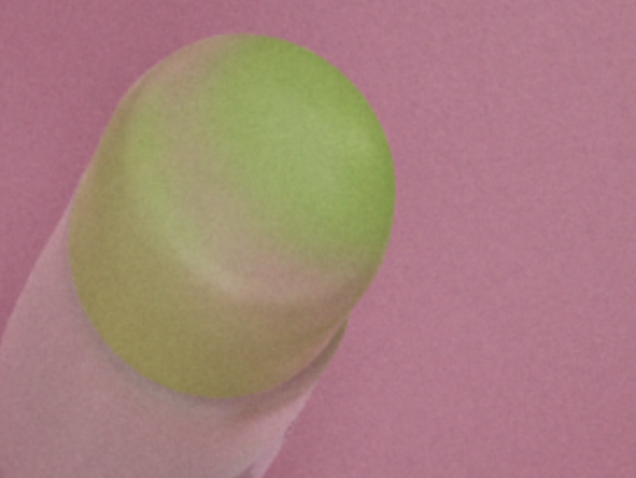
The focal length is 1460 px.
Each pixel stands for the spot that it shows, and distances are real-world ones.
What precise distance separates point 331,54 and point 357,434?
8.4cm

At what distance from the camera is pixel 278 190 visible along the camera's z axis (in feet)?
0.581

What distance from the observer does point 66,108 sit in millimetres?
288

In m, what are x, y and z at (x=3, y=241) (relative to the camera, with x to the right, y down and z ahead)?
(-0.058, 0.000, 0.272)

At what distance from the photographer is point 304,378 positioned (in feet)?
0.655

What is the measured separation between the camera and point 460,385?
0.936 feet

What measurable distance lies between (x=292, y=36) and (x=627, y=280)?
0.288 ft

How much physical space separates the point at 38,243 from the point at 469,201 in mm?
90

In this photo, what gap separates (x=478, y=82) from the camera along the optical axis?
31.9 cm

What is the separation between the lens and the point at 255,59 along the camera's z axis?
0.187m

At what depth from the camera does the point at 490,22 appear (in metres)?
0.327

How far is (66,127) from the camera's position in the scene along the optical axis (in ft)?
0.938

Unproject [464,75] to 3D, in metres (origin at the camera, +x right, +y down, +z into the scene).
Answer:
(0.032, -0.036, 0.318)

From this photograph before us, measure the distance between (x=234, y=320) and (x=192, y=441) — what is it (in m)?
0.030

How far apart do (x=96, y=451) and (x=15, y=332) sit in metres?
0.028

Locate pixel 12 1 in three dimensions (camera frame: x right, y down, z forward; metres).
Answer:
(-0.062, -0.048, 0.295)

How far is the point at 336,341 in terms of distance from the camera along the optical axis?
20.4 centimetres
